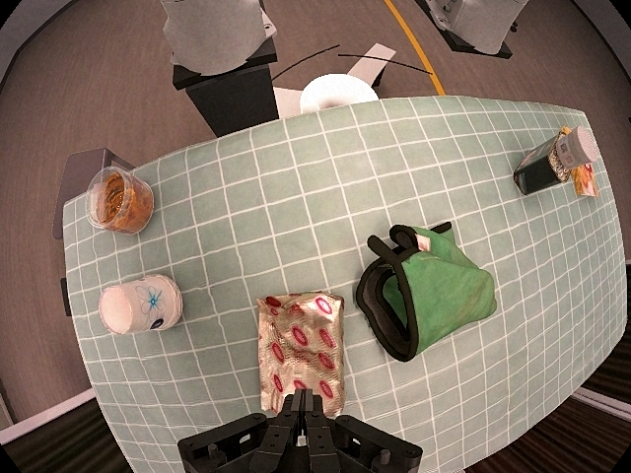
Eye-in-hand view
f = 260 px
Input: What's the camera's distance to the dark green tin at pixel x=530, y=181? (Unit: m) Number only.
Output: 0.294
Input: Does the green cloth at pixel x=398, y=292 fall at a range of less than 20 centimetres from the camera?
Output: No.
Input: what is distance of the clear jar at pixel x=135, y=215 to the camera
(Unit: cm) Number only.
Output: 27.5
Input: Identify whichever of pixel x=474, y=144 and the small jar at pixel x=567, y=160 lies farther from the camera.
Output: pixel x=474, y=144
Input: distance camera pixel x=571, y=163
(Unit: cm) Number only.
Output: 22.3
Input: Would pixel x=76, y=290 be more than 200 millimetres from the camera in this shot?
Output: Yes.
